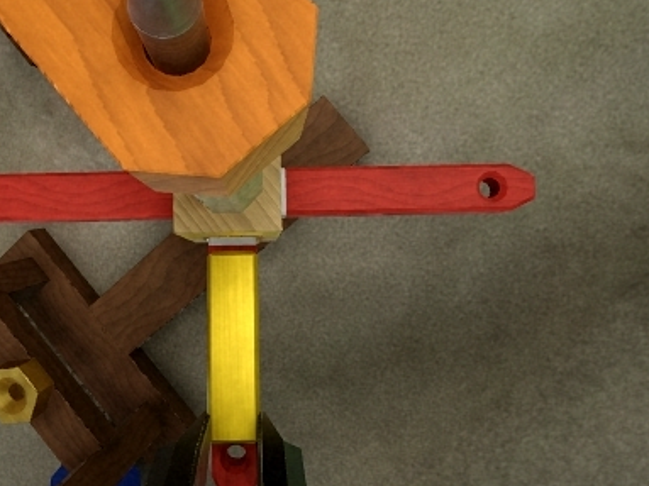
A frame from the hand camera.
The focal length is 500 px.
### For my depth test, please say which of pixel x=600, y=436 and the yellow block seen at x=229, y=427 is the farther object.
pixel x=600, y=436

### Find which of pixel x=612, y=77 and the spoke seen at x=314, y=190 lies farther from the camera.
pixel x=612, y=77

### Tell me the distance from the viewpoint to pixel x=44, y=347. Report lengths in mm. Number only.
232

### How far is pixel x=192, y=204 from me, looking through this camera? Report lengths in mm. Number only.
152

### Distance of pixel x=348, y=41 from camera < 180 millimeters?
no

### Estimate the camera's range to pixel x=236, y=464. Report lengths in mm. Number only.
182

